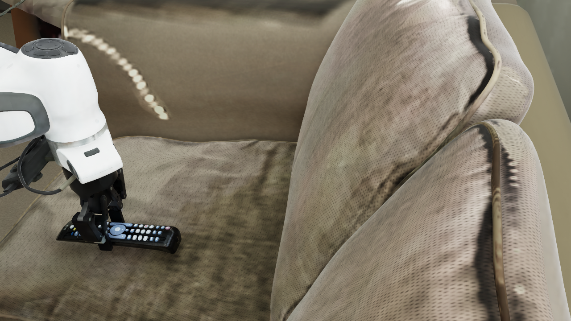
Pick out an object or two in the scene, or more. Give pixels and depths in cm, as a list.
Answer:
- black remote controller [130, 237]: 95.5 cm

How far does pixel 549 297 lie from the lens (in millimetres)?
355

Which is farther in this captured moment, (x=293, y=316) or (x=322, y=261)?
(x=322, y=261)

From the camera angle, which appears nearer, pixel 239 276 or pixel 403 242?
pixel 403 242

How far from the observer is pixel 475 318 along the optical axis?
13.35 inches

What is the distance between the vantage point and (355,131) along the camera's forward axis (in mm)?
682

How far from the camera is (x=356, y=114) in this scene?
698mm

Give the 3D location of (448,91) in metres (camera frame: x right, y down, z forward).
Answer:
(0.163, -0.069, 0.579)

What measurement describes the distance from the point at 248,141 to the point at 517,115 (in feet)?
2.68

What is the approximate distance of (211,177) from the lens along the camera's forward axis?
1.17 meters

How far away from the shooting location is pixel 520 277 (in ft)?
1.17

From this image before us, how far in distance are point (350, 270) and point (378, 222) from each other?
58 mm

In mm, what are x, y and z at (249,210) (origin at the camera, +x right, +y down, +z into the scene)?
(-66, 92, 1073)

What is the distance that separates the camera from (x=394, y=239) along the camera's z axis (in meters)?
0.47

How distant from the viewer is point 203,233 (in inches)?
40.33

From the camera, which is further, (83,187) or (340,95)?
(83,187)

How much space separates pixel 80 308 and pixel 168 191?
0.29 metres

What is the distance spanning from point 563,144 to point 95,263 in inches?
29.24
